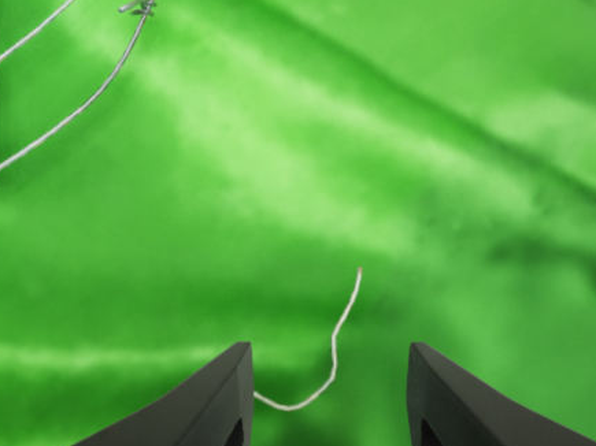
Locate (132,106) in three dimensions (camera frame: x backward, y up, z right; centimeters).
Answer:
(-15.3, 3.4, -4.8)

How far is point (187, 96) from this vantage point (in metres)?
0.152

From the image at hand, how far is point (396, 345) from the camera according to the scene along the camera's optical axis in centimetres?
13.2

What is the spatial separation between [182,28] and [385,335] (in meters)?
0.107

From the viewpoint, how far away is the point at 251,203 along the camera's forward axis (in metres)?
0.143

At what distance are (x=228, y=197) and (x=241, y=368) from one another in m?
0.065

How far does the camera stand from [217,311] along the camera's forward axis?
5.38 inches

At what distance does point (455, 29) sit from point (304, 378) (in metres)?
0.108

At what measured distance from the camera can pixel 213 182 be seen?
14.5 centimetres

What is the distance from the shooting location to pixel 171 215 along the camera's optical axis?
14.4 cm

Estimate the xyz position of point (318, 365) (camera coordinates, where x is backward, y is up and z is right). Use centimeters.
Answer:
(-13.2, -3.6, 0.5)

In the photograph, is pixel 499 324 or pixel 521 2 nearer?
pixel 499 324

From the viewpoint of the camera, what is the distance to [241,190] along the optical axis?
0.144 meters

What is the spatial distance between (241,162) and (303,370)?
59 mm

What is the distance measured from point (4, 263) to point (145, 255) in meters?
0.039

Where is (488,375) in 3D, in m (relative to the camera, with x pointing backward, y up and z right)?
(-0.129, -0.038, 0.048)

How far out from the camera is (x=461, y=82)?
147 mm

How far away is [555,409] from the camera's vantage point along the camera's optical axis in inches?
4.96

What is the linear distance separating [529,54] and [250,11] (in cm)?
8.3
